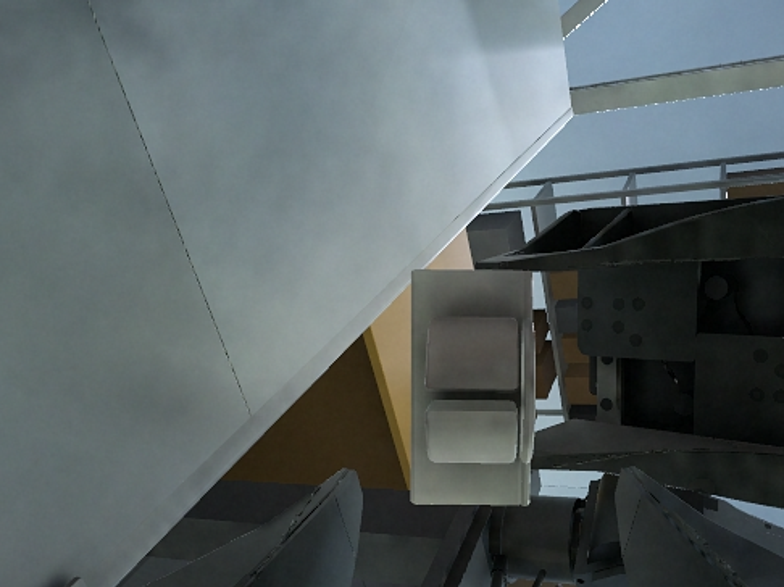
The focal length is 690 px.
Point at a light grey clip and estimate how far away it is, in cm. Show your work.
Position in the image: (455, 432)
Opposite edges: (473, 269), (473, 504)
Apparent span = 504 - 269 = 235 px
Actual span: about 6.0 cm
Distance from the camera = focal length * actual span / apparent span = 690 * 6.0 / 235 = 17.6 cm
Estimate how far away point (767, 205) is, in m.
0.230
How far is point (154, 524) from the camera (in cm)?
23.7
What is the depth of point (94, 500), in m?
0.215
